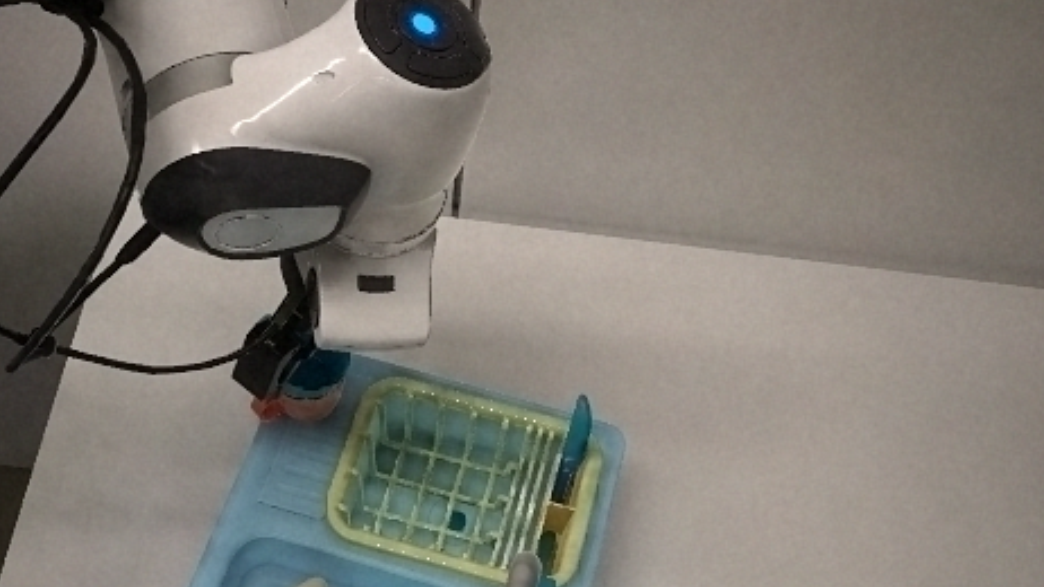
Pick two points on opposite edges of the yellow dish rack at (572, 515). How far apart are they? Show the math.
Actual span ≈ 18.5 cm
Edges: (341, 452), (589, 518)
Span in the image = √((589 − 341)² + (518 − 452)²) = 257 px
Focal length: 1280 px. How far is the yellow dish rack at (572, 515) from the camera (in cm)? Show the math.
Depth = focal length × actual span ÷ span in the image = 1280 × 18.5 ÷ 257 = 92.1 cm
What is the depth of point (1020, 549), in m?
1.03
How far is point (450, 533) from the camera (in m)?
0.97
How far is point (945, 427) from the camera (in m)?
1.08
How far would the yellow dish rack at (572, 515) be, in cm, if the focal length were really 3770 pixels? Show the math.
Depth = focal length × actual span ÷ span in the image = 3770 × 18.5 ÷ 257 = 271.4 cm
